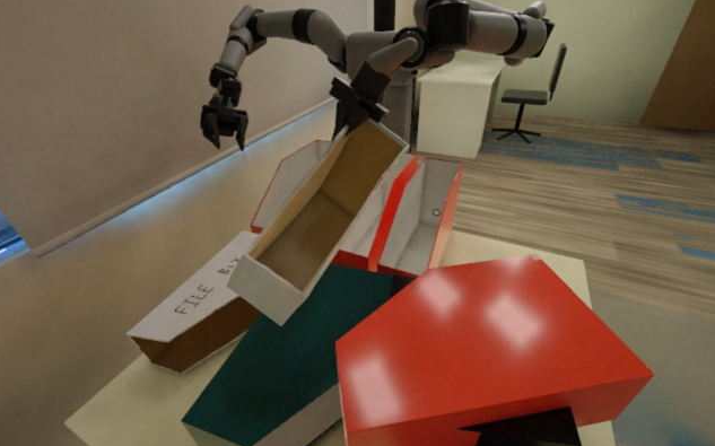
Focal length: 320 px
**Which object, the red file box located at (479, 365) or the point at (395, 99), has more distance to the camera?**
the point at (395, 99)

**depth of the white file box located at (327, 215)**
0.717 m

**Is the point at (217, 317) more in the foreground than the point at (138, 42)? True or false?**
true

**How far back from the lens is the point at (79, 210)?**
0.922 m

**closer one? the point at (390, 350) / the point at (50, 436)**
the point at (390, 350)

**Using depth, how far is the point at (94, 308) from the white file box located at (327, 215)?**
0.900 m

